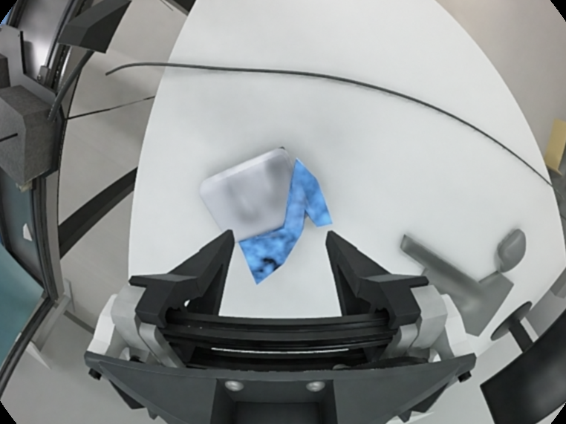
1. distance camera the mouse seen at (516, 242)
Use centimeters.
26.1
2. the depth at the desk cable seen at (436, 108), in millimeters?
194
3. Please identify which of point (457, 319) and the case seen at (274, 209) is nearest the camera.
point (457, 319)
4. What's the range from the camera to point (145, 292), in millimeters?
77
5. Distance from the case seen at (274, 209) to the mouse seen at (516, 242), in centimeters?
42.0
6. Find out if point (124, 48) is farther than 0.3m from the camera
Yep
